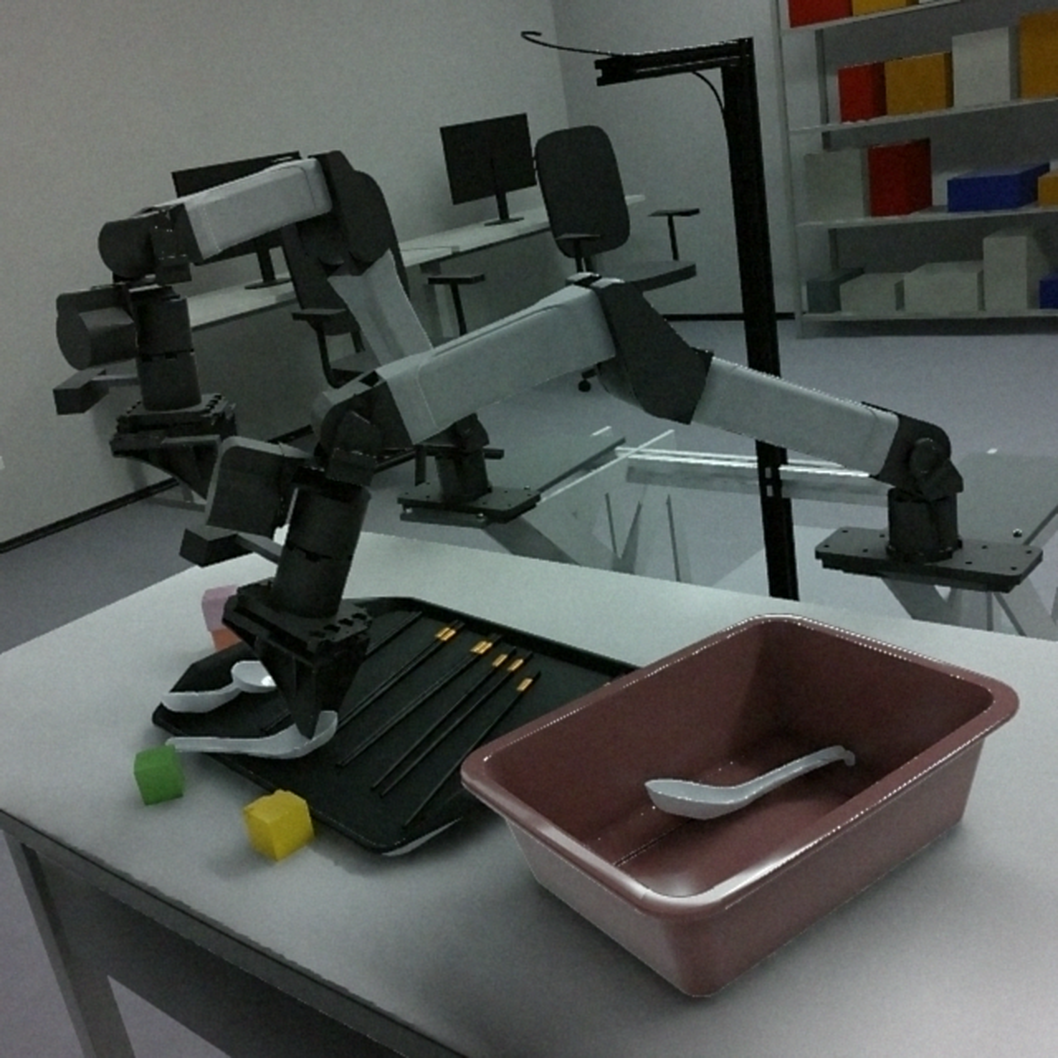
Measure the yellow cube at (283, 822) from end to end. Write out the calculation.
True size ≈ 4.9 cm
Opposite edges: (249, 838), (308, 812)
Size in pixels = √((308 − 249)² + (838 − 812)²) = 64 px
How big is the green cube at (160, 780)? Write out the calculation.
True size ≈ 4.5 cm
Opposite edges: (152, 748), (166, 801)
Size in pixels = √((166 − 152)² + (801 − 748)²) = 55 px
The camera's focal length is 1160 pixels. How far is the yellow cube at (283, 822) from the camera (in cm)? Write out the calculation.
Depth = focal length × true size / size in pixels = 1160 × 4.9 / 64 = 88.8 cm
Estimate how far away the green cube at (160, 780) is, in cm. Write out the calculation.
Depth = focal length × true size / size in pixels = 1160 × 4.5 / 55 = 94.9 cm
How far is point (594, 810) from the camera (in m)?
0.79
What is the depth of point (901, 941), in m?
0.66
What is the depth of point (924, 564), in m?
1.07
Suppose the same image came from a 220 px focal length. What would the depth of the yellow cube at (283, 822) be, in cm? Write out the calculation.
Depth = focal length × true size / size in pixels = 220 × 4.9 / 64 = 16.8 cm
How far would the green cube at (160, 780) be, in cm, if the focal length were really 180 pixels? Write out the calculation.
Depth = focal length × true size / size in pixels = 180 × 4.5 / 55 = 14.7 cm
